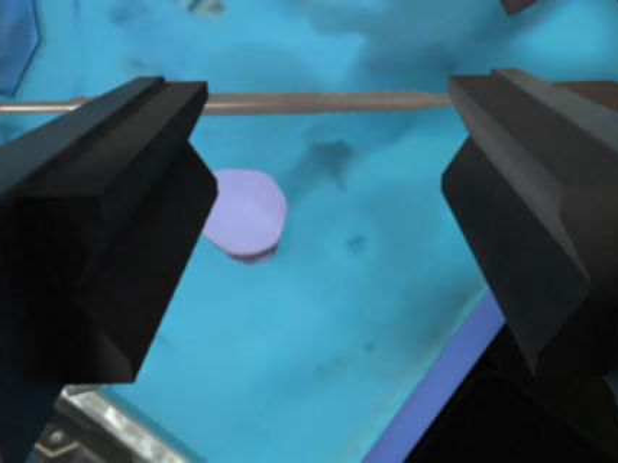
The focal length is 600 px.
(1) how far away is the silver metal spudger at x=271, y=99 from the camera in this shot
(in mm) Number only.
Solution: 130
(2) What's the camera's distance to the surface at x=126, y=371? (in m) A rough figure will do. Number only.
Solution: 0.06
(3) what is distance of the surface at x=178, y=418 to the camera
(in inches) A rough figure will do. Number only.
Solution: 5
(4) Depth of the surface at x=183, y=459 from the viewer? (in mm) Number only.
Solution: 130
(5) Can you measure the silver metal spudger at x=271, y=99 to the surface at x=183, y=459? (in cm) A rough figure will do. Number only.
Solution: 8
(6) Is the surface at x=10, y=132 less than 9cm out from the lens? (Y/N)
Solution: N
